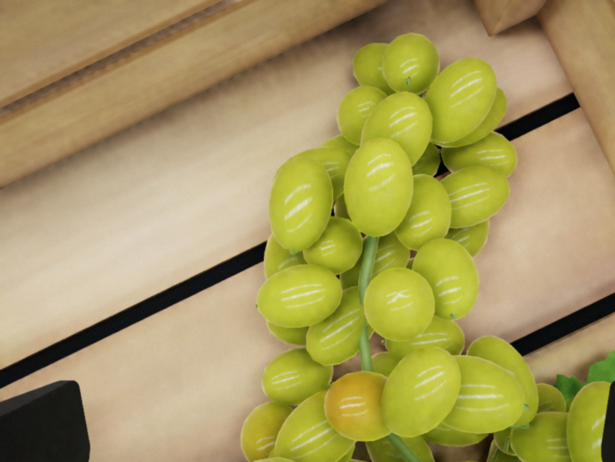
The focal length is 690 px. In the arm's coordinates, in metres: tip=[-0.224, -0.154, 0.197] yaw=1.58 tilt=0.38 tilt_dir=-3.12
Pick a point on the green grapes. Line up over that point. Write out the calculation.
Green grapes: at (471, 403)
Going straight down, the gripper lands at: (358, 325)
Gap right in the picture: about 0.030 m
Gap up in the picture: about -0.015 m
Picture right, in the arm's axes = (cos(yaw), sin(yaw)) = (cos(1.58), sin(1.58)) = (-0.009, 1.000)
Picture up, in the arm's axes = (-sin(yaw), cos(yaw)) = (-1.000, -0.009)
Move = gap right * picture right + gap up * picture up = 0.030 * (-0.009, 1.000) + (-0.015) * (-1.000, -0.009) = (0.015, 0.030) m
Goal = tip + move = (-0.224, -0.154) + (0.015, 0.030) = (-0.209, -0.124) m
Length of the move = sqrt(0.015^2 + 0.030^2) = 0.034 m
Lined up before the move (within 0.02 m)? 0.034 >= 0.02, so no
